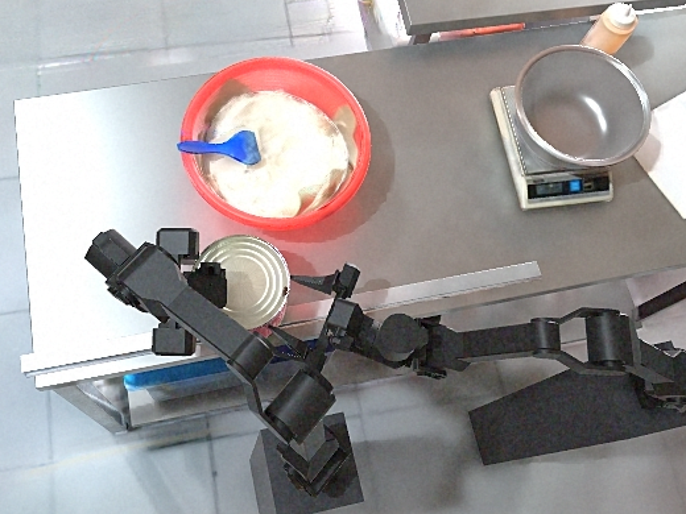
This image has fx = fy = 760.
How wide is the steel mixing bowl located at (x=594, y=102) from the gripper's point of view? A rough figure will do.
24 centimetres
Please estimate how far the metal rail located at (x=499, y=274) lies from the red plastic bowl located at (x=314, y=83). A rough figure will do.
48 centimetres
